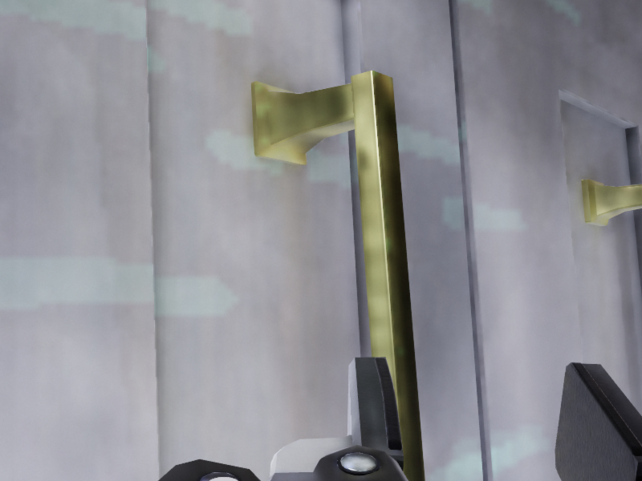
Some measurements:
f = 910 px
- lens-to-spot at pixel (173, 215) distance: 0.212 m.
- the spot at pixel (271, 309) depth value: 0.236 m.
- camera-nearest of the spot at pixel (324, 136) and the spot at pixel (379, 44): The spot at pixel (324, 136).
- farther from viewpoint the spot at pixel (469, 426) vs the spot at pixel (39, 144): The spot at pixel (469, 426).
